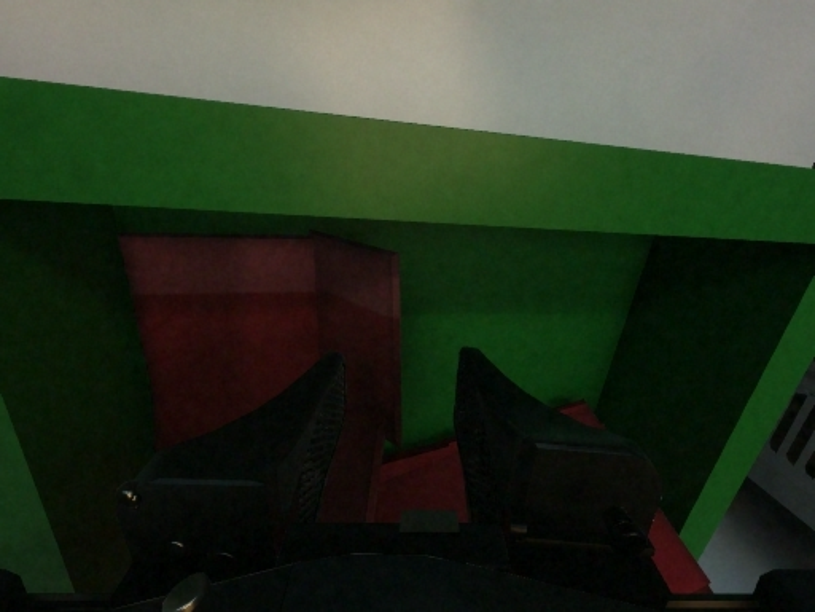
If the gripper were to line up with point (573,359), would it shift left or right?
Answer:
Right
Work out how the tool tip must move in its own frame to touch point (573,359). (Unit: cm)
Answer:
Right by 10cm, then down by 4cm, then forward by 7cm
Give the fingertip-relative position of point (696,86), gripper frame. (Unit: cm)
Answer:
Right by 13cm, then up by 10cm, then forward by 8cm
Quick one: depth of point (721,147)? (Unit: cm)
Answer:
19cm
